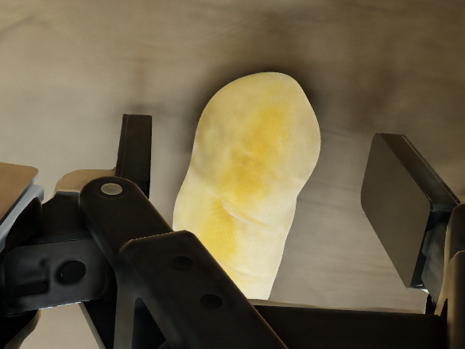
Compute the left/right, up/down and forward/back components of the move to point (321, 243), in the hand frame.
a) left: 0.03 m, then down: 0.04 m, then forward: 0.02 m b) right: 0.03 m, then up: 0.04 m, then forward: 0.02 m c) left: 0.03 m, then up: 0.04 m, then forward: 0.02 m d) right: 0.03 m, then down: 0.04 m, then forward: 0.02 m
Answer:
d)
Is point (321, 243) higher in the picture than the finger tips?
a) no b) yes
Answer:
a)
